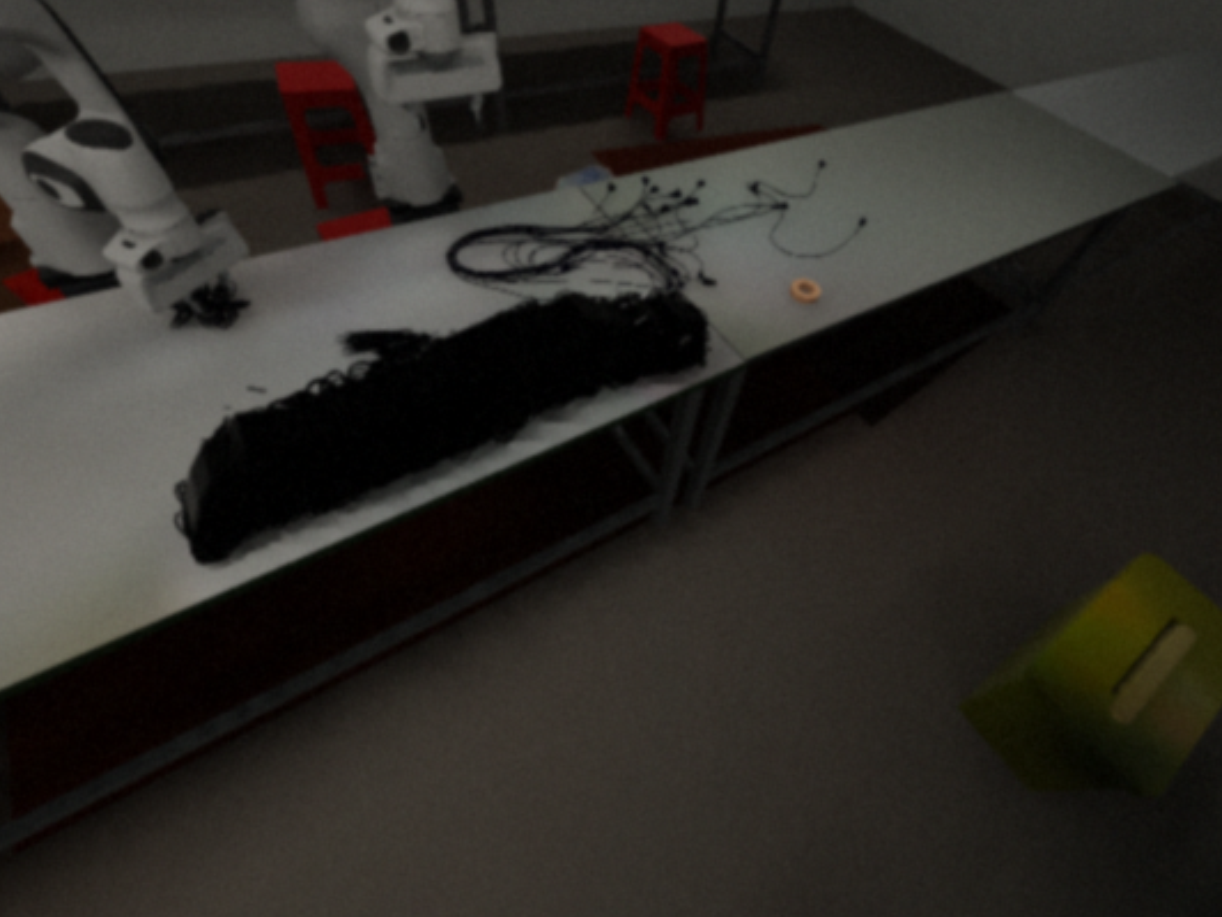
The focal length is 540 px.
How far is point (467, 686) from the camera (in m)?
1.39
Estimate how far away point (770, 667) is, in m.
1.51
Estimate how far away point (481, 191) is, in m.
2.64
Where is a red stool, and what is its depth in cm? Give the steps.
Pixel: (306, 86)
Endpoints: (294, 138), (367, 115)
Size in pixels = sqrt((367 - 294)^2 + (138 - 115)^2) = 77 px
Physical size: about 30.2 cm
Depth = focal length * physical size / size in pixels = 540 * 30.2 / 77 = 211.8 cm
